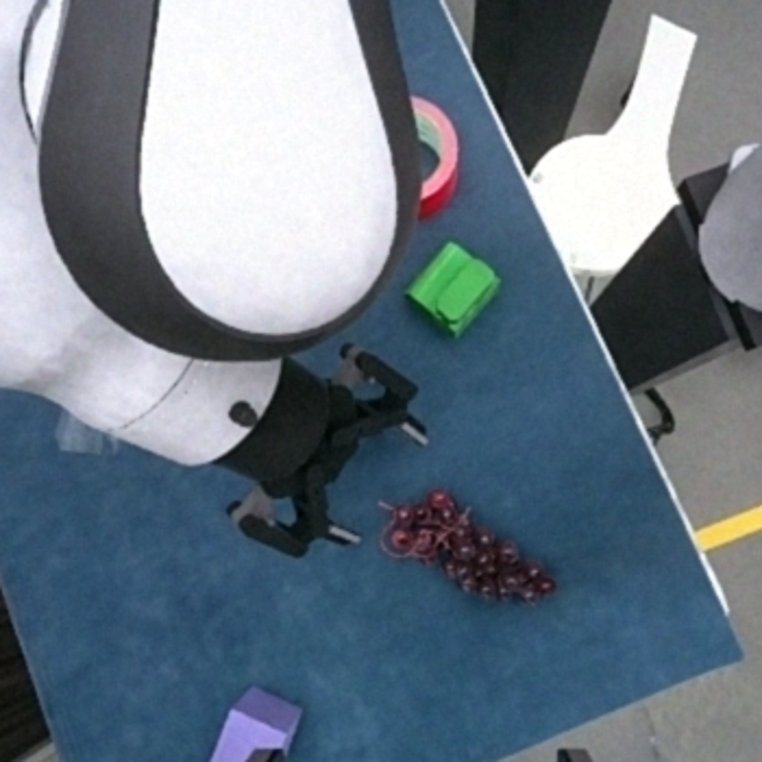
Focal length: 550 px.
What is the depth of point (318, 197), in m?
0.132
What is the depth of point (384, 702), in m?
0.489
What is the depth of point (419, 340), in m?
0.517
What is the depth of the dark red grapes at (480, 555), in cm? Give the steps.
Actual size ~ 16.8 cm
Endpoints: (379, 502), (552, 594)
Size in the image = sqrt((552 - 379)**2 + (594 - 502)**2) = 196 px
Distance from the camera = focal length * actual size / size in the image = 550 * 16.8 / 196 = 47.1 cm
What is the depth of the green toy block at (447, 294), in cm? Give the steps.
Actual size ~ 6.7 cm
Endpoints: (428, 317), (478, 259)
Size in the image = sqrt((478 - 428)**2 + (317 - 259)**2) = 77 px
Distance from the camera = focal length * actual size / size in the image = 550 * 6.7 / 77 = 47.9 cm
